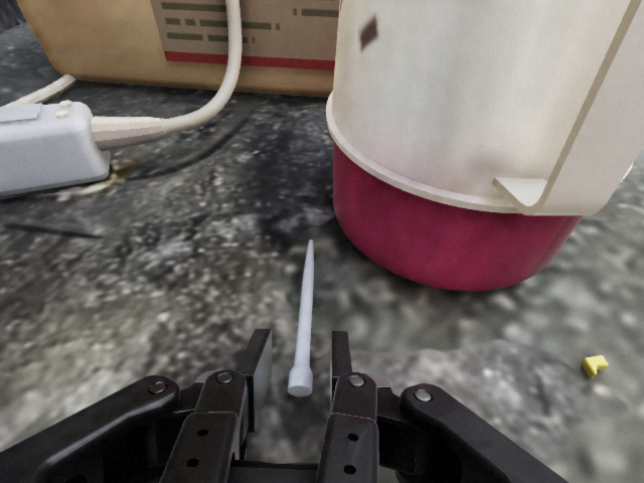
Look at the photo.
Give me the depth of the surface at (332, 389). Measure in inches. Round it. About 5 inches.
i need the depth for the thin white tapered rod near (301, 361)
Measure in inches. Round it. About 6 inches.
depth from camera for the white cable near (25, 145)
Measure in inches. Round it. About 9 inches.
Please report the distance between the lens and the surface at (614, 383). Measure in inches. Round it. About 6 inches.
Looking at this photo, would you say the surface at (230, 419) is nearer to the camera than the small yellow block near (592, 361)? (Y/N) Y.
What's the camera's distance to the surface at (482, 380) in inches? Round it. About 6 inches.
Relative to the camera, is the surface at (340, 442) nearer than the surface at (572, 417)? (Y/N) Y.
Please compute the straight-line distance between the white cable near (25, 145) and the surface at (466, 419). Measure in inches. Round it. About 11 inches.
